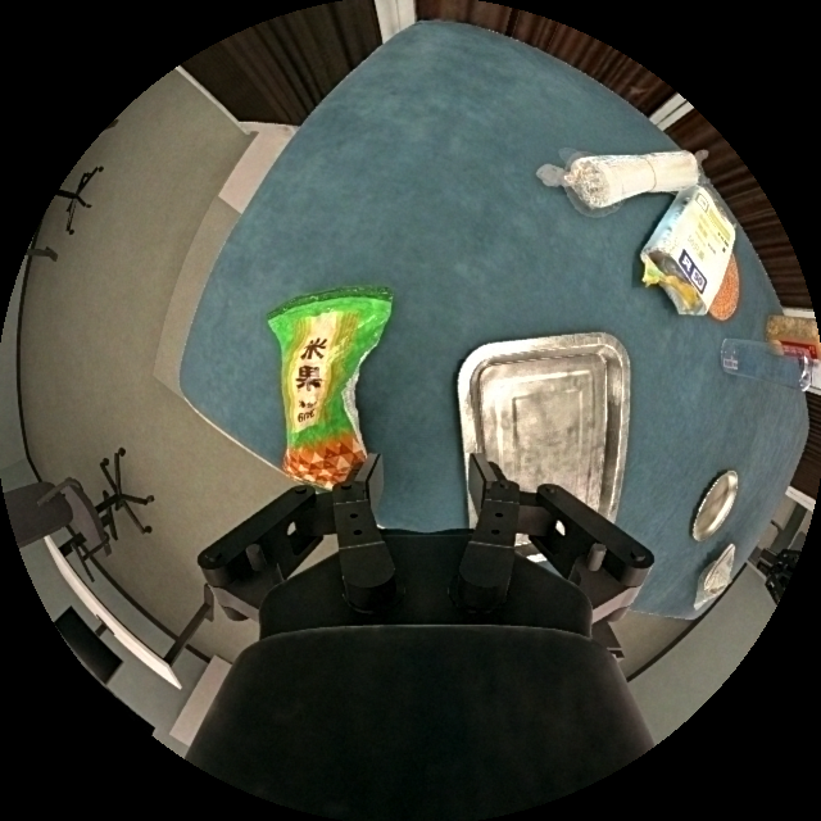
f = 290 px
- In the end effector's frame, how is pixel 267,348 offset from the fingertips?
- Left 0.159 meters, up 0.071 meters, forward 0.120 meters
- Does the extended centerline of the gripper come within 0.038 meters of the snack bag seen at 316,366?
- No
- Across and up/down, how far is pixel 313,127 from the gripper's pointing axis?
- Left 0.123 meters, up 0.336 meters
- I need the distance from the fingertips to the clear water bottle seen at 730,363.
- 0.442 meters
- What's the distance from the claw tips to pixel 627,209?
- 0.358 meters
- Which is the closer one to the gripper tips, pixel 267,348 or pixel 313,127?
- Pixel 267,348
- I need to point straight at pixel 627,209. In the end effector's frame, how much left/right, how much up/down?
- Right 0.234 meters, up 0.245 meters
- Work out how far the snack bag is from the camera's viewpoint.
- 0.189 meters
